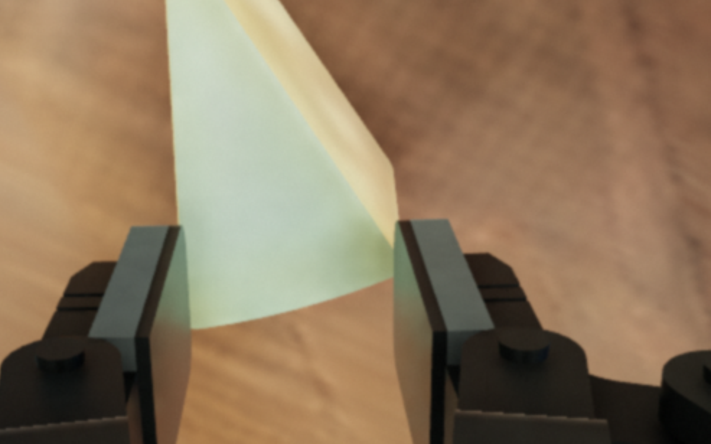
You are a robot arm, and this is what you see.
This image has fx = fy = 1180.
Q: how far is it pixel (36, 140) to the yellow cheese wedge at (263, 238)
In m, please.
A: The straight-line distance between pixel (36, 140) and the yellow cheese wedge at (263, 238) is 0.056 m.
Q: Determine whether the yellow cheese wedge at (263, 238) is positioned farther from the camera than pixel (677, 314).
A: No
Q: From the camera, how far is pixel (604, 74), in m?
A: Pixel (604, 74) is at a depth of 0.198 m.
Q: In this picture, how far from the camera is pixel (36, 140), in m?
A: From the viewpoint of this photo, pixel (36, 140) is 0.201 m away.
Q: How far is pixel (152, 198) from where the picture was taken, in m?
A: From the lens, pixel (152, 198) is about 0.205 m away.
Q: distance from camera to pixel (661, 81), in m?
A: The distance between the lens and pixel (661, 81) is 0.198 m.
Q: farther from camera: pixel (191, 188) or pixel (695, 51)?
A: Between pixel (191, 188) and pixel (695, 51), the one lying at greater depth is pixel (695, 51).
